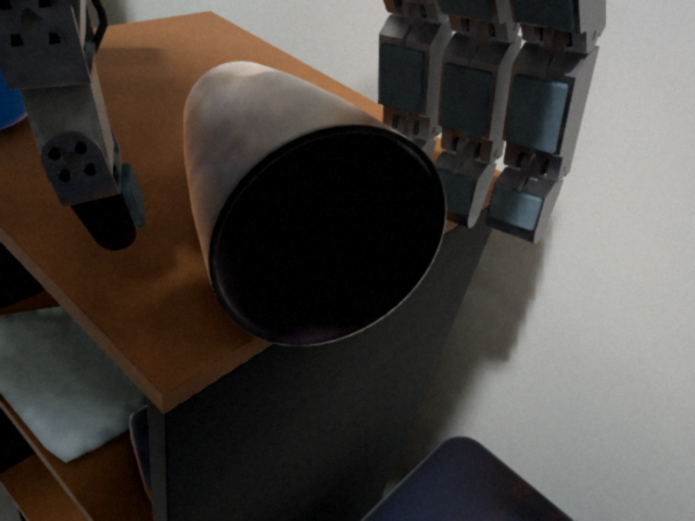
How far off is the white cup at (300, 178) from whoever took this picture in cm?
30.8 centimetres

Not the pixel distance, the real one: how far is the white cup at (300, 178) from the surface at (662, 266) in cm?
20.4 centimetres

As seen in the photo, which lies farther from the camera: the surface at (662, 266) or the surface at (3, 180)?
The surface at (662, 266)

Depth of the surface at (21, 168) from the viewer in cm?
29.2 centimetres

Depth to the surface at (559, 288), please. In cm, please.
38.5 centimetres

depth check: the surface at (655, 121) vs the surface at (165, 450), which is farther
The surface at (655, 121)

What's the depth to the surface at (414, 176) in cm?
23.5 centimetres

